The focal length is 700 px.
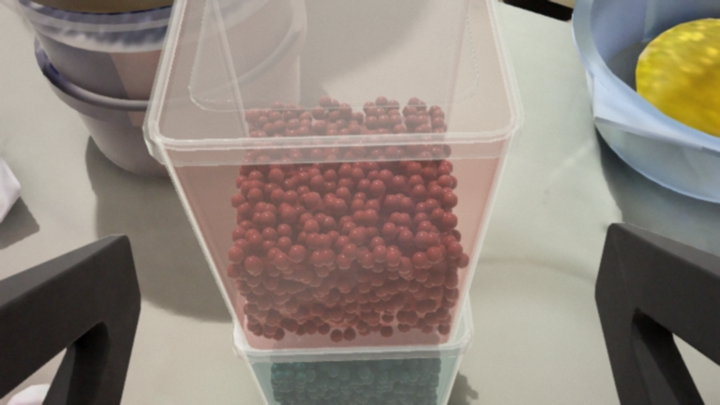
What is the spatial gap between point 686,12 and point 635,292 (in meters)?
0.233

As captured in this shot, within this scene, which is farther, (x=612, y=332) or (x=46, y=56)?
(x=46, y=56)

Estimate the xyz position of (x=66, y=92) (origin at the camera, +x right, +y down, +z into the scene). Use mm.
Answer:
(-98, -37, 235)

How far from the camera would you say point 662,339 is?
0.098 meters

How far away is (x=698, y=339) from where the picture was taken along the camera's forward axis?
80mm

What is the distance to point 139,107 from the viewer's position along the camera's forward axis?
0.229m

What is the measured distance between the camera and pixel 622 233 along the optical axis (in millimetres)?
101

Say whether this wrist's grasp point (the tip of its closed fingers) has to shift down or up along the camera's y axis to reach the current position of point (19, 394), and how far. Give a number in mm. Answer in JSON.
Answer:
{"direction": "down", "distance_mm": 43}

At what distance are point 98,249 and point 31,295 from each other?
2.0 centimetres

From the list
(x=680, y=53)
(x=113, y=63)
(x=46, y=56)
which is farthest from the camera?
(x=680, y=53)

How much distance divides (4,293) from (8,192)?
18.7cm

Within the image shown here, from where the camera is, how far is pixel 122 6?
0.198 meters

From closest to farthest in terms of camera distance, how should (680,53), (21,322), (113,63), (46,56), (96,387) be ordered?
(21,322), (96,387), (113,63), (46,56), (680,53)

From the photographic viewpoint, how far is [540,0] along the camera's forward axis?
1.461 meters

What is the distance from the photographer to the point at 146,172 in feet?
0.862

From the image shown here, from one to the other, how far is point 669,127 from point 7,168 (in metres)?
0.224

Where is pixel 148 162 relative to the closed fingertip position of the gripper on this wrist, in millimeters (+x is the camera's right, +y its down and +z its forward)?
(-78, -24, 145)

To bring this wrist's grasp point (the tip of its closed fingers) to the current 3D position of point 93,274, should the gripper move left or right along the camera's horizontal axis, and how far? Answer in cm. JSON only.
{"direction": "left", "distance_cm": 3.7}

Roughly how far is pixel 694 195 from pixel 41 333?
22.3 centimetres

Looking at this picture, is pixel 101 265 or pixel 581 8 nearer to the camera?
pixel 101 265

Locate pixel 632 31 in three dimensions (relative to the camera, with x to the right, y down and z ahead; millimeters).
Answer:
(111, -70, 287)

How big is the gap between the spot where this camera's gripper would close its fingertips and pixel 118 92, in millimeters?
148

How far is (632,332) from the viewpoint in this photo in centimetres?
9.8

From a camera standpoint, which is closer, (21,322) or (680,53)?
(21,322)

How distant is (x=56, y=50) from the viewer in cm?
22.3

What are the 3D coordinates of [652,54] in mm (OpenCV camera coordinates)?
(112, -57, 269)

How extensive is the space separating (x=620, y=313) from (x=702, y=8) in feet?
0.759
